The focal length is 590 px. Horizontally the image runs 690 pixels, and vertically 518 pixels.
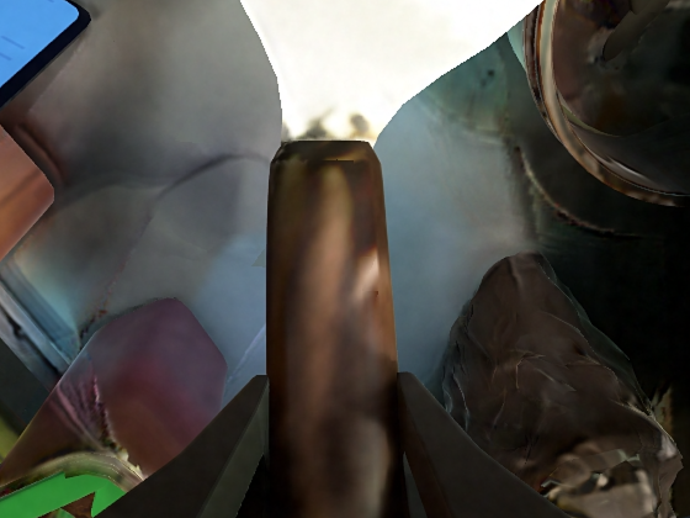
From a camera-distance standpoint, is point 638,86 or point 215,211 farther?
point 215,211

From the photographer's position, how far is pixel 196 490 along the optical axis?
0.224 ft

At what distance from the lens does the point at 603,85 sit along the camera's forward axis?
0.262 metres

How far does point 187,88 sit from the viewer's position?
1.069ft

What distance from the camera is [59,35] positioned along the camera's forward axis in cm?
28.0

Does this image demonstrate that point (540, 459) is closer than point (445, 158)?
Yes

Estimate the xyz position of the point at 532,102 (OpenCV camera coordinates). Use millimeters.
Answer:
(106, -88, 333)

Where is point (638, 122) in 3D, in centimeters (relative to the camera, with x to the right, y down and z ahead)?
(13.3, -6.2, 26.8)

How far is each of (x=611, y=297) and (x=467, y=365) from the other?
0.109 meters

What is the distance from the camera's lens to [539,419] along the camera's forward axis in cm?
33.0

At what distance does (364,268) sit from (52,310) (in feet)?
1.146

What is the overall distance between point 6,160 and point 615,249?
365 mm

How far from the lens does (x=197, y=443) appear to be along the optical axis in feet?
0.265

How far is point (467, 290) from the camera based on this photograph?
39.2 centimetres

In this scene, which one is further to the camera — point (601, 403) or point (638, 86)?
point (601, 403)

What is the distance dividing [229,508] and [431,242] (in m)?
0.309

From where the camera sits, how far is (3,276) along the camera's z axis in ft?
1.252

